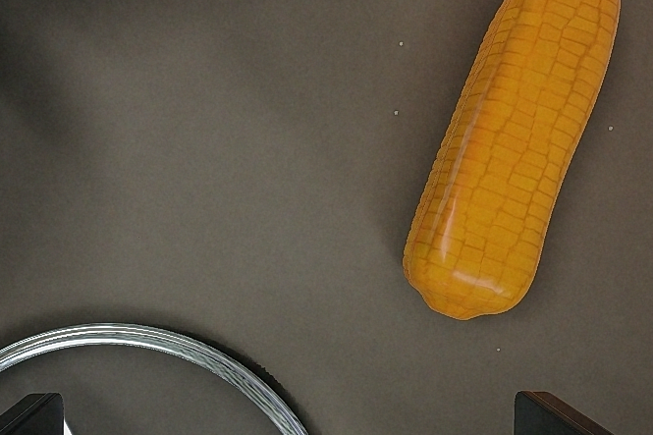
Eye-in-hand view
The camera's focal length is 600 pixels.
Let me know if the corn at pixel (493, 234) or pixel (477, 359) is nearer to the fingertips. the corn
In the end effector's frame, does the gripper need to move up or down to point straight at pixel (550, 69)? up
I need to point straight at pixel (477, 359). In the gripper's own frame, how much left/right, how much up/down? right 74 mm, down 12 mm
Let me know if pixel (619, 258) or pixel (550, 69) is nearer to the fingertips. pixel (550, 69)
